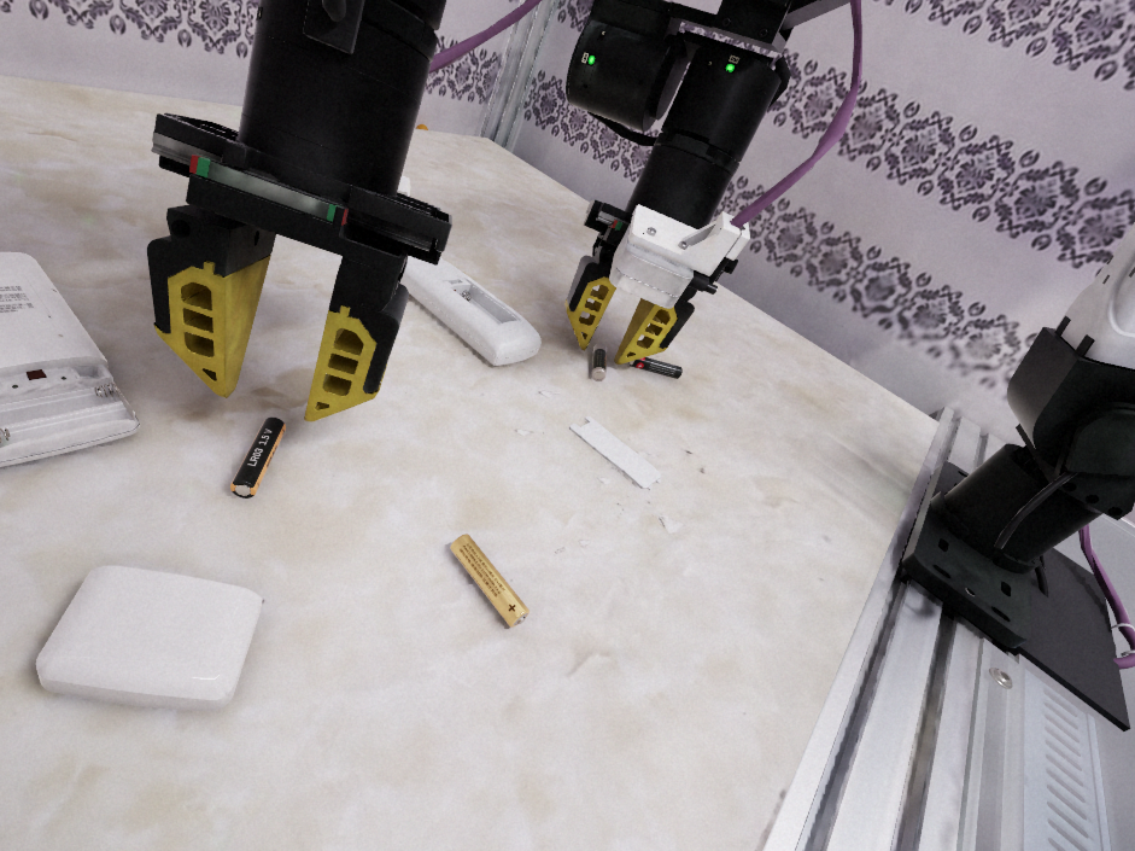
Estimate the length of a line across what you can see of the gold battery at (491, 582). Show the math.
Physical span: about 4.5 cm
Edge pixels: (456, 538), (523, 622)
Span in the image = sqrt((523 - 456)^2 + (622 - 538)^2) = 107 px
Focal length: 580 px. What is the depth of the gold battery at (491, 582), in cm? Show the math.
Distance = focal length * physical span / span in the image = 580 * 4.5 / 107 = 24.4 cm
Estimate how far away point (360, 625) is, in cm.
21.3
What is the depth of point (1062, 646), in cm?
35.3
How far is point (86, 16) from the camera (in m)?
0.508
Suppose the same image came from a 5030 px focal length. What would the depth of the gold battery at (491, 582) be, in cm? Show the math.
Distance = focal length * physical span / span in the image = 5030 * 4.5 / 107 = 211.5 cm
